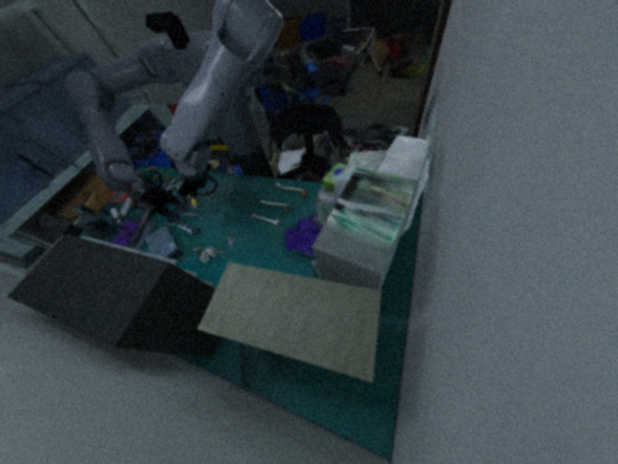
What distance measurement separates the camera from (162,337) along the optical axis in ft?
1.609

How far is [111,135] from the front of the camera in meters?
0.825

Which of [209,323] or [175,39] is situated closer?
[209,323]

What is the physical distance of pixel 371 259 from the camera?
406mm

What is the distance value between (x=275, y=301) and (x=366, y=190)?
30.1 centimetres

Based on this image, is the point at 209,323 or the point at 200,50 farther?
the point at 200,50

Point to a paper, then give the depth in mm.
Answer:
(290,158), 1581 mm

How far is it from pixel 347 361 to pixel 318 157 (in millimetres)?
1390

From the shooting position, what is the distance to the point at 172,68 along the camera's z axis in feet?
2.593

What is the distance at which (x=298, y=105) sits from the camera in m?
1.358

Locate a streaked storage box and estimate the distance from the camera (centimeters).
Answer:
(372, 216), 45.3 centimeters

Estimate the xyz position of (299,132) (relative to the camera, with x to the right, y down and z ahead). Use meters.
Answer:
(-0.060, -0.657, 1.468)

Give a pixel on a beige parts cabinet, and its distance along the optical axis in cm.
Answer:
(322, 308), 39.8 cm

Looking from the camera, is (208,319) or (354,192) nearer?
(208,319)

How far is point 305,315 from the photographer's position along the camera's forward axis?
1.302 ft

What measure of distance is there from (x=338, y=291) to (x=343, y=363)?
0.113 metres

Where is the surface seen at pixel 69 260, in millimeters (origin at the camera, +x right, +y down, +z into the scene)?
(-575, 68, 534)

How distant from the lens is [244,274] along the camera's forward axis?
0.462 metres

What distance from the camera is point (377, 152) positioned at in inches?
27.62

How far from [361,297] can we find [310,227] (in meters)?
0.445
